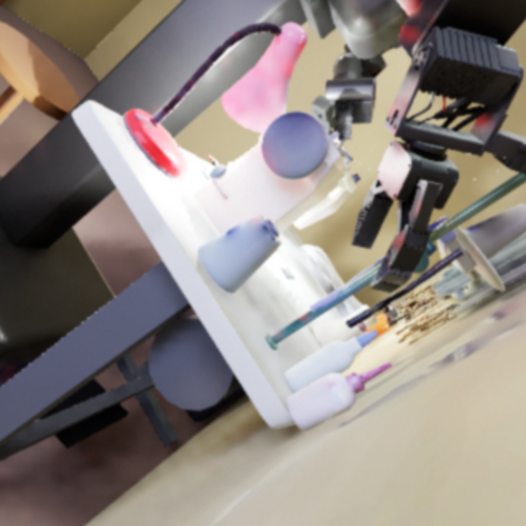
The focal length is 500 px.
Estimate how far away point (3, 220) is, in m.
1.334
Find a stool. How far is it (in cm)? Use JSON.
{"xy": [47, 80], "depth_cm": 150.4}
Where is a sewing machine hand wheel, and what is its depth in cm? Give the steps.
Location: (290, 156)
Edge pixels: (295, 111), (295, 179)
Size in pixels = 179 − 111 = 68 px
Real size ≈ 10.1 cm
Depth = focal length × real size / size in pixels = 500 × 10.1 / 68 = 74.3 cm
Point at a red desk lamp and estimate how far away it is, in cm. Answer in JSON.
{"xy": [252, 100], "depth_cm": 82.3}
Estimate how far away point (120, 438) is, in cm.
155.4
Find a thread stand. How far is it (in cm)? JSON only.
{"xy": [465, 259], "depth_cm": 65.2}
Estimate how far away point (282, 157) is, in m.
0.755
